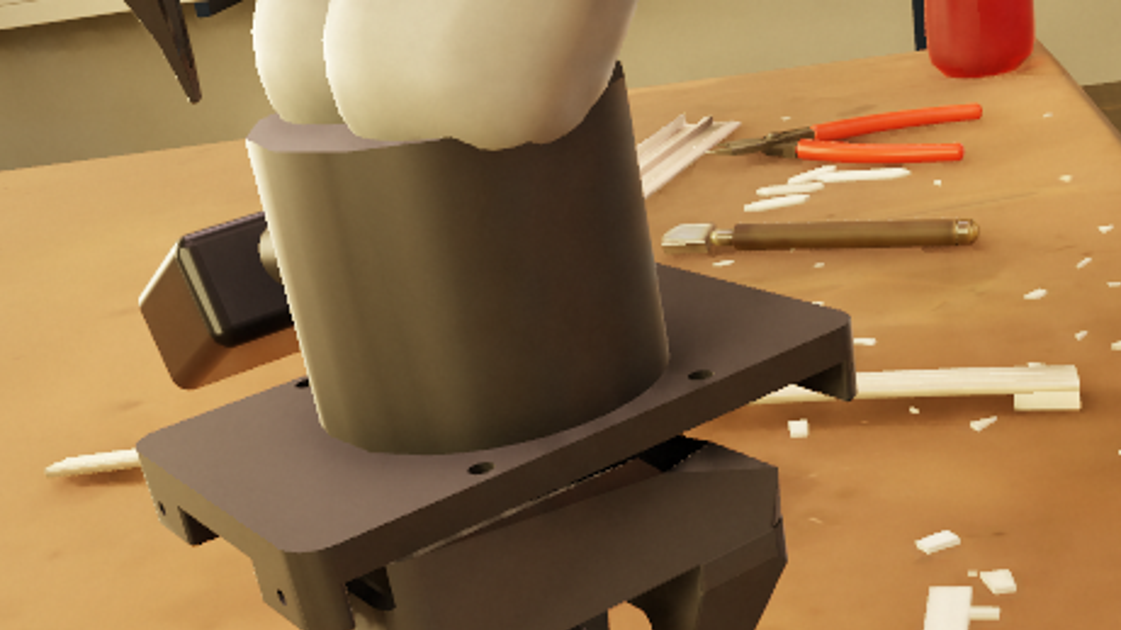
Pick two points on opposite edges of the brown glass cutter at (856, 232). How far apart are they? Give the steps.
True size ≈ 17.0 cm
Edges: (661, 239), (979, 229)
Size in the image = √((979 - 661)² + (239 - 229)²) = 318 px
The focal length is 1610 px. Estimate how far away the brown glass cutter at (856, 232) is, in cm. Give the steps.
Distance = focal length × true size / size in the image = 1610 × 17.0 / 318 = 86.1 cm
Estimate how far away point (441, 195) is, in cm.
21.6
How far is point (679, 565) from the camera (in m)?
0.248
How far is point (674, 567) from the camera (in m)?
0.248
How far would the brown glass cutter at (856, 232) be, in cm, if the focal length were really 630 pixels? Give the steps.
Distance = focal length × true size / size in the image = 630 × 17.0 / 318 = 33.7 cm
